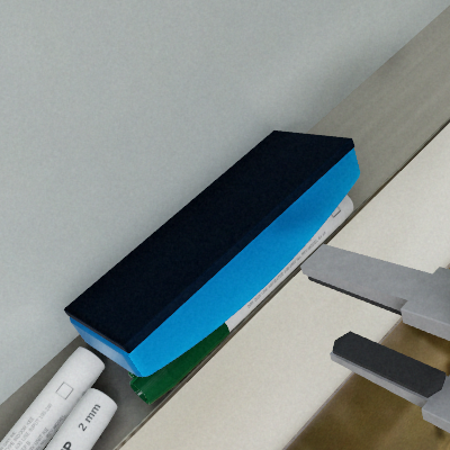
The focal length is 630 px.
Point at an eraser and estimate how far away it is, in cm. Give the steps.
Location: (117, 309)
Edge pixels: (101, 352), (352, 139)
Size in pixels = sqrt((352 - 101)**2 + (352 - 139)**2) = 329 px
True size ~ 15.1 cm
Depth = focal length * true size / size in pixels = 630 * 15.1 / 329 = 28.9 cm
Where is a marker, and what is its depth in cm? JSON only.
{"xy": [59, 405], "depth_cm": 27.6}
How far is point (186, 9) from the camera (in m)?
0.226
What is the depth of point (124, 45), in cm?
21.4
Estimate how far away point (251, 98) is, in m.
0.296
